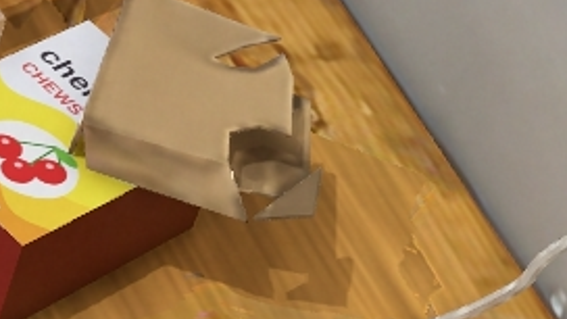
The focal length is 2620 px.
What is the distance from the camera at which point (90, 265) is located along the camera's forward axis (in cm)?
138.4

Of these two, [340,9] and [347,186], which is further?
[340,9]

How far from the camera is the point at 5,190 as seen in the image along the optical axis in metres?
1.33

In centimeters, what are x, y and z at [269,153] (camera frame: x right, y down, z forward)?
(-0.7, -0.3, 141.3)

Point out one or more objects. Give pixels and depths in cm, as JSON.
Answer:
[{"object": "brown cardboard packaging", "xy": [176, 92], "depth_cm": 138.0}]

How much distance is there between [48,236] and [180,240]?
138 millimetres

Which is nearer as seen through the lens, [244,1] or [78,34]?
[78,34]

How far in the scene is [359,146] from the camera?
1.55 meters

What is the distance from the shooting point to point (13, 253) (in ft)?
4.31

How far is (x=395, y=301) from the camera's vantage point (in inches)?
57.54

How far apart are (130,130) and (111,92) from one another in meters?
0.03

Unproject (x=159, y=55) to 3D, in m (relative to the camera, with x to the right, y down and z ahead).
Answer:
(-0.066, -0.056, 1.398)

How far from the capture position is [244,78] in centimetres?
140.6

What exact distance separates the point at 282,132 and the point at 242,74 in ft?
0.15

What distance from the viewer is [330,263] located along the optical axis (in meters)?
1.47

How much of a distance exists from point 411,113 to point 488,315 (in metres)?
0.17

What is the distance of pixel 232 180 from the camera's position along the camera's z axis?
1355 mm
